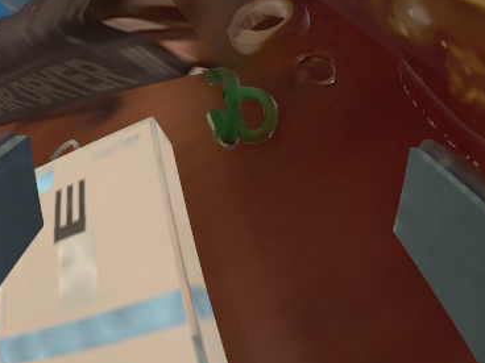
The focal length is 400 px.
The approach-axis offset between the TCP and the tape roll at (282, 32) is 16.4 centimeters.
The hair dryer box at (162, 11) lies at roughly 21.0 centimeters from the camera.
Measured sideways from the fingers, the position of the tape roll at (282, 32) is 3.6 centimeters to the right.
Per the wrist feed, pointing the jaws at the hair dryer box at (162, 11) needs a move up.
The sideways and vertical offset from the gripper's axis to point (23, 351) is 8.1 centimeters to the left and 9.2 centimeters down.
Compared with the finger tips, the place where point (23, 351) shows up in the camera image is lower.
